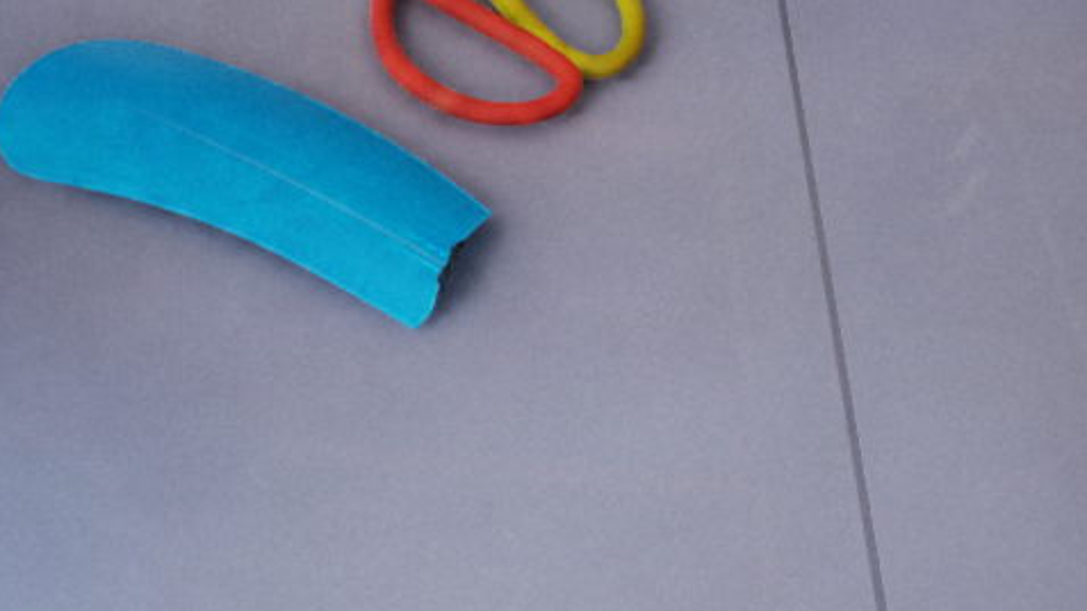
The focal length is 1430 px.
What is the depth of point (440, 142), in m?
0.505
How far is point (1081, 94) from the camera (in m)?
0.561
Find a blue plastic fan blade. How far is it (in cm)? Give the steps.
Pixel: (393, 261)
Opposite edges: (18, 76), (460, 252)
Apparent size = sqrt((460 - 18)**2 + (252 - 76)**2) = 476 px
Actual size ~ 16.3 cm
Depth = focal length * actual size / apparent size = 1430 * 16.3 / 476 = 49.0 cm
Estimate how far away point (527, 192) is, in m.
0.495
